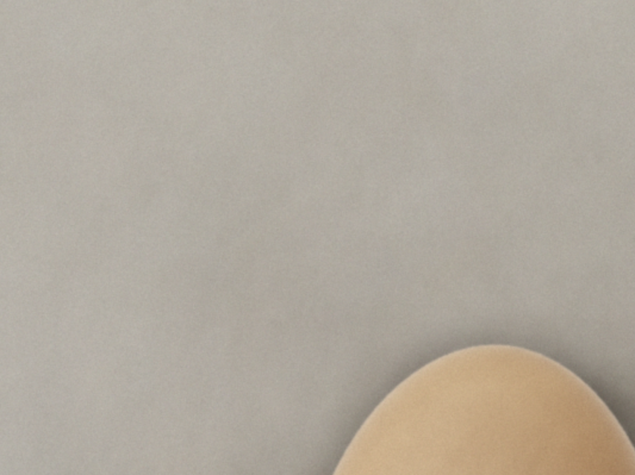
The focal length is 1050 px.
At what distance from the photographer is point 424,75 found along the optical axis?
0.16 m

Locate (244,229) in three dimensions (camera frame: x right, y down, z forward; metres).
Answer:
(-0.010, -0.001, 0.151)

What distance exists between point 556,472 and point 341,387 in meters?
0.05

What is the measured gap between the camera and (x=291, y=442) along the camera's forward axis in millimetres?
140

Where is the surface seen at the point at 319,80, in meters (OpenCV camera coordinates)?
(0.000, -0.023, 0.158)

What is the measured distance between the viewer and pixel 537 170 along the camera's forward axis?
0.15 m

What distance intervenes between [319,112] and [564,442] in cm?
7.0

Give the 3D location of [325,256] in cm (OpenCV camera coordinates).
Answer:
(0.1, 0.3, 14.8)

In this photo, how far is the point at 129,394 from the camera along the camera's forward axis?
0.472ft

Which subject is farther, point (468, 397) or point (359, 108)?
point (359, 108)

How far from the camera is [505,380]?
10.9 centimetres

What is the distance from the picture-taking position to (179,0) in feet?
0.54

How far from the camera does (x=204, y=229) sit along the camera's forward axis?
0.15 meters

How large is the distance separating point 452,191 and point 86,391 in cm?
5.8

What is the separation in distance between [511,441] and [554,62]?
73 mm

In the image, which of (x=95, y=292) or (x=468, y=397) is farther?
(x=95, y=292)

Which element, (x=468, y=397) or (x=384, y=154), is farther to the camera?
(x=384, y=154)

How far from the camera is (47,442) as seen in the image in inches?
5.61

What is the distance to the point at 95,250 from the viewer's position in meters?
0.15

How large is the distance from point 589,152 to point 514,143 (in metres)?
0.01
